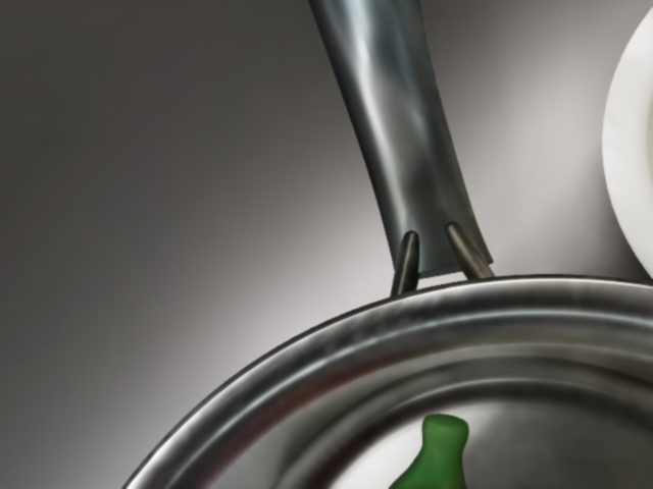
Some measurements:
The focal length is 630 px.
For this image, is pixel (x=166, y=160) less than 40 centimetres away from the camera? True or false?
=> True
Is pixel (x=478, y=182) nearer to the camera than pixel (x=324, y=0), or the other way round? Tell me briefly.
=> Pixel (x=324, y=0) is nearer.
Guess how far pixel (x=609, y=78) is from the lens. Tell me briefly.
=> Looks like 18.9 centimetres.
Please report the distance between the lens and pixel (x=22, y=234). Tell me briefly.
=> 22.8 centimetres or so.
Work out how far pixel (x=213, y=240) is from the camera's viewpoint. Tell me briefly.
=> It's roughly 20.9 centimetres from the lens.
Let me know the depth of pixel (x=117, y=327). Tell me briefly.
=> Close to 21.1 centimetres.
